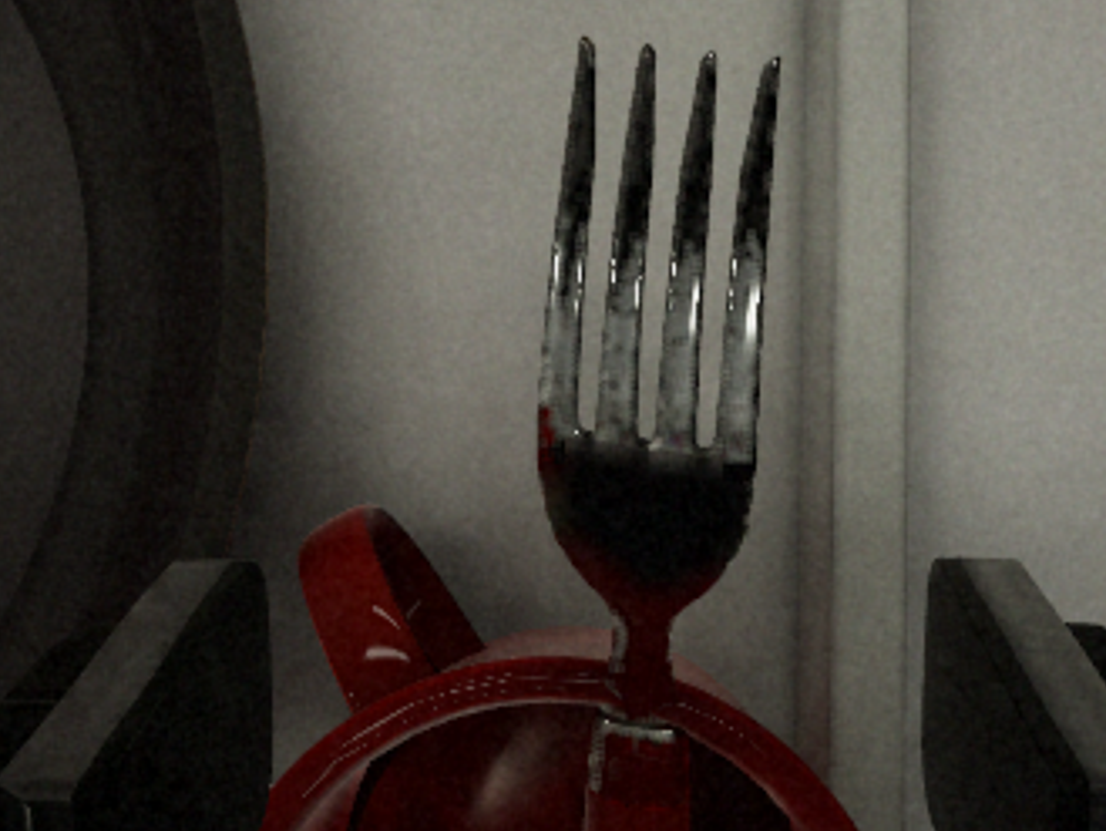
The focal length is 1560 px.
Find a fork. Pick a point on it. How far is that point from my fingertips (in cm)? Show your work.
Where the fingertips would meet: at (594, 661), depth ≈ 12.9 cm
Fork: at (677, 496), depth ≈ 17.2 cm
Ahead = object depth − fingertip depth = 17.2 − 12.9 = 4.3 cm
Right of the fingertips ≈ 0.8 cm
Down from the fingertips ≈ -0.6 cm
Distance = √(ahead² + right² + down²) = √(4.3² + 0.8² + (-0.6)²) = 4.4 cm
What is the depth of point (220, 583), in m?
0.115
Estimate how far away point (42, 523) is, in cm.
27.4
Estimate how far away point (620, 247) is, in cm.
16.0
